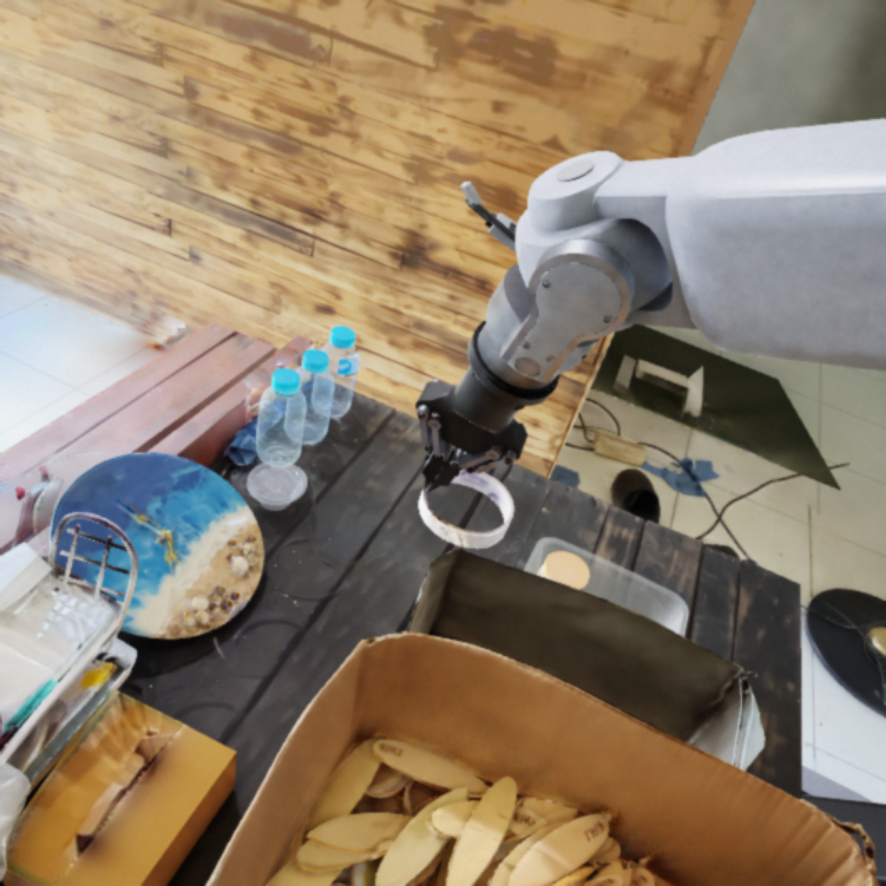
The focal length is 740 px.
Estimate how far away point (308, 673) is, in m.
0.70
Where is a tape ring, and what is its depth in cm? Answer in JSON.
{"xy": [463, 537], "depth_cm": 63.9}
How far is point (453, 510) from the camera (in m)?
0.92
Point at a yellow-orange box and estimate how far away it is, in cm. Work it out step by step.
Pixel: (119, 769)
Opposite edges: (51, 771), (182, 861)
Span in pixels = sqrt((182 - 51)^2 + (861 - 771)^2) = 159 px
Physical span: about 11.7 cm
Depth = focal length * physical span / span in pixels = 740 * 11.7 / 159 = 54.5 cm
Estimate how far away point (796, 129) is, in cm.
34.8
